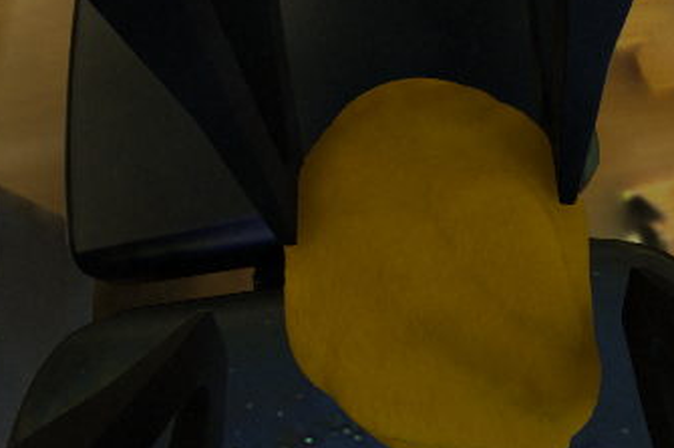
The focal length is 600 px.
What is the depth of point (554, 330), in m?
0.102
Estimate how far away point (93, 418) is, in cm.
7.2
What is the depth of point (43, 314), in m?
0.545
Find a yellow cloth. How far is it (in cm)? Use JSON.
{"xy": [409, 189], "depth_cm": 11.5}
